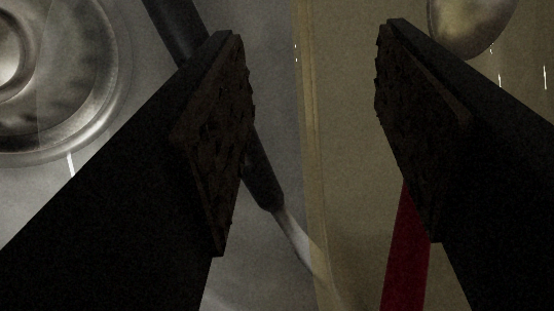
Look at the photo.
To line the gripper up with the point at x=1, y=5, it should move 4 inches left and 0 inches up.
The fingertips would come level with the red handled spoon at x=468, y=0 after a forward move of 2 inches.
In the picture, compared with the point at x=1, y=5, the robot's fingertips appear lower.
